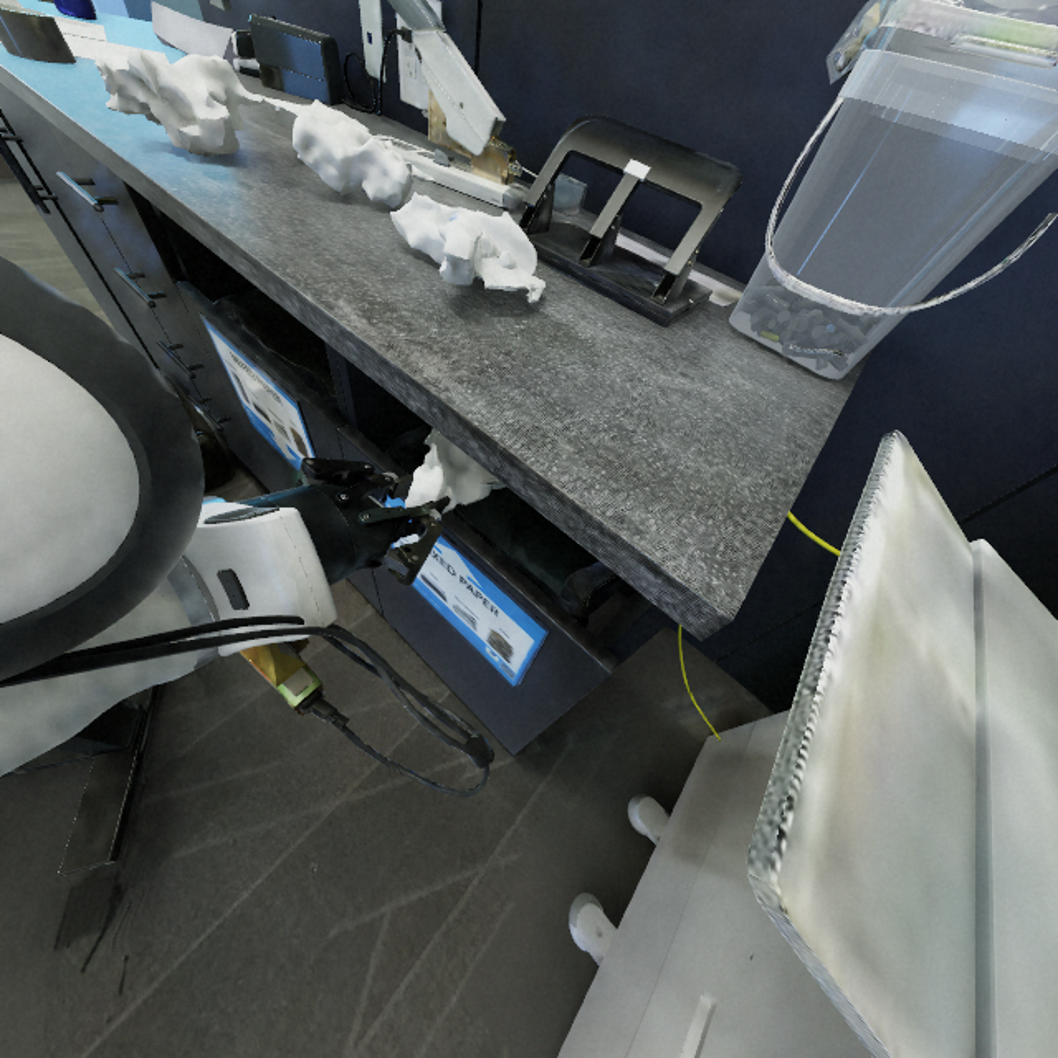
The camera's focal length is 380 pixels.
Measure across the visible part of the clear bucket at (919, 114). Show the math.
Physical size ~ 22.9 cm
Opposite edges: (805, 146), (1013, 262)
Apparent size = sqrt((1013 - 805)**2 + (262 - 146)**2) = 238 px
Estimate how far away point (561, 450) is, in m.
0.281
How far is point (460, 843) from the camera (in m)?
0.797
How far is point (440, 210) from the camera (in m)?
0.419
